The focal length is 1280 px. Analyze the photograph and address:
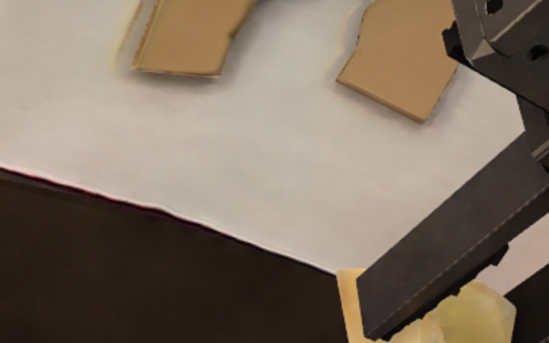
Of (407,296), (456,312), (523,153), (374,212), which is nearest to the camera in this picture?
(523,153)

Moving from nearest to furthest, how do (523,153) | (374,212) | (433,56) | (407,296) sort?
(523,153) → (407,296) → (374,212) → (433,56)

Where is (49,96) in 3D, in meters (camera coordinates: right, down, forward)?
(-0.086, -0.029, 0.495)

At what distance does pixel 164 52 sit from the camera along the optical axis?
0.499m

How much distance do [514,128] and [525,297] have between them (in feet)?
0.460

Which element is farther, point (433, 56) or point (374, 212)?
point (433, 56)

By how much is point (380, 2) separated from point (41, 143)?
0.145 meters

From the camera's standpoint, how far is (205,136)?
0.479 m

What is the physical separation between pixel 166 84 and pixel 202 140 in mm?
36

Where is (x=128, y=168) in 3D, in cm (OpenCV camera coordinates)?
(-5.3, -0.1, 46.7)

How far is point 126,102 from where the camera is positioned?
49.4cm

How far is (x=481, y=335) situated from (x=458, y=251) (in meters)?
0.050

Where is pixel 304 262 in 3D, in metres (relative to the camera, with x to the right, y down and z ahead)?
(0.011, 0.032, 0.454)

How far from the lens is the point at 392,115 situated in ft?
1.615

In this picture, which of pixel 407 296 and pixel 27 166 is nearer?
pixel 407 296

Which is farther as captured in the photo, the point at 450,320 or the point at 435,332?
the point at 450,320

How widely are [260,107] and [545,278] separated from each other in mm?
170

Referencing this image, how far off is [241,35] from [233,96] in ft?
0.096

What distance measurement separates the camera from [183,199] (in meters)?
0.461

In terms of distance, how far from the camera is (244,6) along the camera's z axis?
50.5 centimetres

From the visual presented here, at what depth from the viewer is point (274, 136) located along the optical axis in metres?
0.487

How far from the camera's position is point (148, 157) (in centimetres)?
46.8

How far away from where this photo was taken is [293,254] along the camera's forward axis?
45.5 cm
